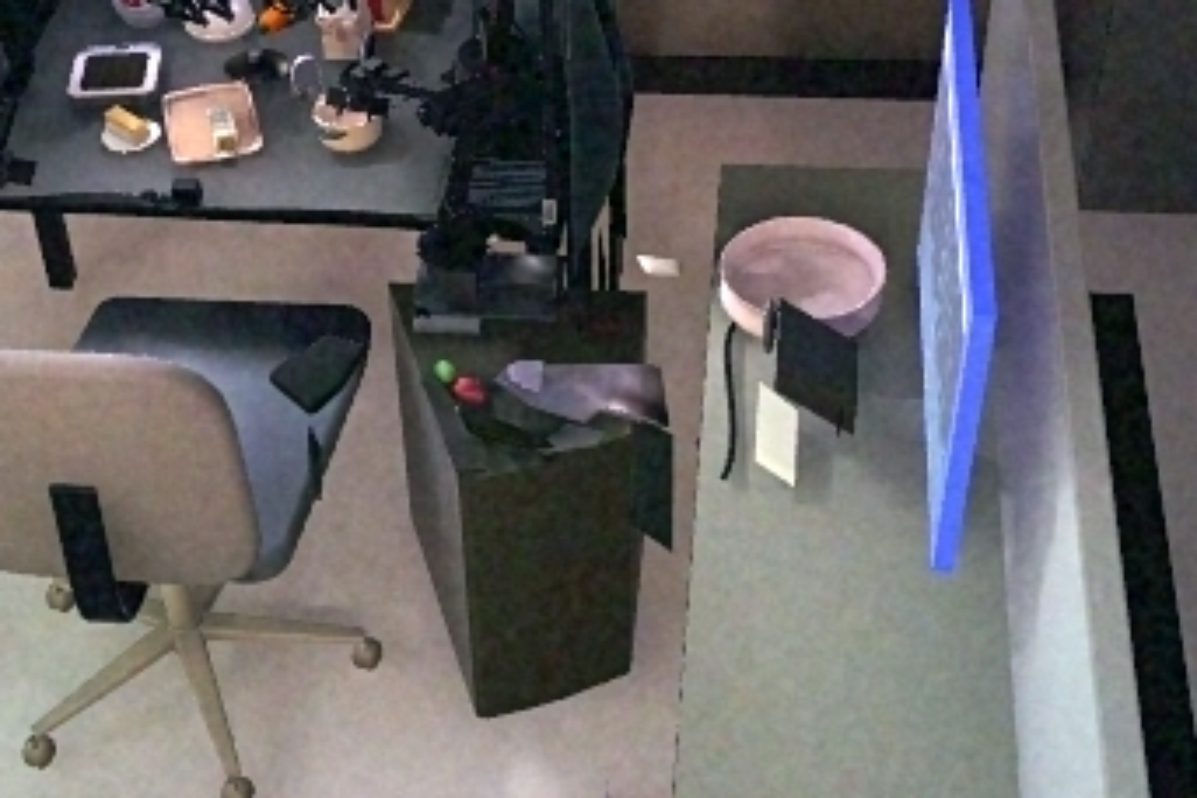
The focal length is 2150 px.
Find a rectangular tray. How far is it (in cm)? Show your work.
Position in the image: (183, 120)
Edges: (168, 131), (255, 114)
Size in pixels = sqrt((255 - 168)^2 + (131 - 114)^2) = 89 px
True size: about 15.1 cm
Distance from the camera = focal length * true size / size in pixels = 2150 * 15.1 / 89 = 364.8 cm
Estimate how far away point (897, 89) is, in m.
4.925
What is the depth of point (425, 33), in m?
3.860
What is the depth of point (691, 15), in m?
4.875
